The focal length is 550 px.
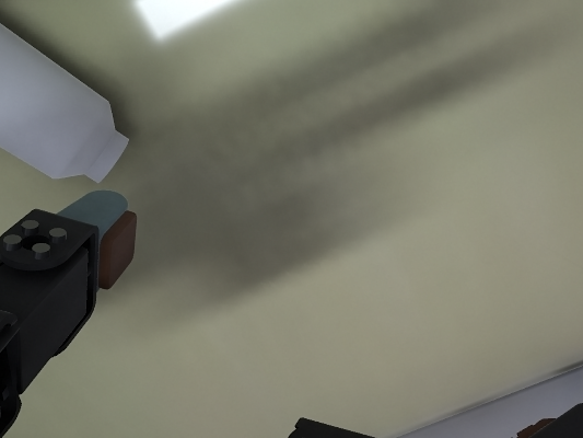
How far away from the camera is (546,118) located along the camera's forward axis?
29.8 centimetres

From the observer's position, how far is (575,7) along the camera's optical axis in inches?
10.65

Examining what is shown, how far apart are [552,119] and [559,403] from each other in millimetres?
199

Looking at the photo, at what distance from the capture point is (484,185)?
31.5 centimetres

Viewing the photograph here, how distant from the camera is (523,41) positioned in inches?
10.89

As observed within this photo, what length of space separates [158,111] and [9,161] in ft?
0.27

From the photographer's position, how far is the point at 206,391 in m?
0.37

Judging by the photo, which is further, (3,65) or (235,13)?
(235,13)

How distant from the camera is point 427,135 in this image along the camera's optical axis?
0.30 meters

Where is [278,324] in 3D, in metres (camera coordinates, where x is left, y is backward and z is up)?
(0.008, -0.352, -0.068)

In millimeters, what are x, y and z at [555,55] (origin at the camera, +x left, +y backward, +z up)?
(-137, -281, 85)

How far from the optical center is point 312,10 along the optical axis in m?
0.26

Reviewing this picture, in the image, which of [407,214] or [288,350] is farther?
[288,350]

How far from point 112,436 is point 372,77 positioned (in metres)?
0.30

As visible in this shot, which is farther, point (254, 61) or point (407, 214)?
point (407, 214)

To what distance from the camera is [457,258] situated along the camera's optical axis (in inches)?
13.30

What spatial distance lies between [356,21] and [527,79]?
9.8 centimetres

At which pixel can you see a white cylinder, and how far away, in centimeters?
[11, 90], 22.6 centimeters
